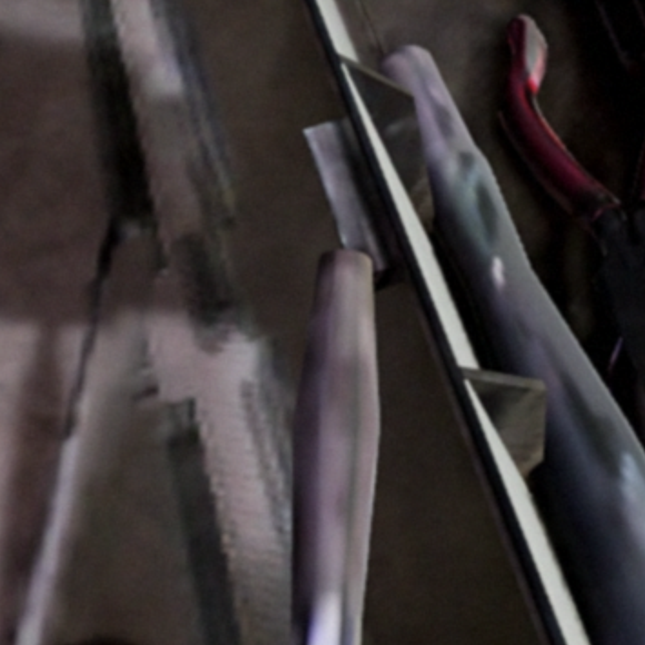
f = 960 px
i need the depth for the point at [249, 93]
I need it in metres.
around 0.342 metres

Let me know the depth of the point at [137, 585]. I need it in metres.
around 0.266 metres

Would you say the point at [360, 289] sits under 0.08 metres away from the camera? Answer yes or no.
no

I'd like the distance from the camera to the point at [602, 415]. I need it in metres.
around 0.229 metres

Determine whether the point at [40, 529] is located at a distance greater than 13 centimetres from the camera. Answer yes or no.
yes

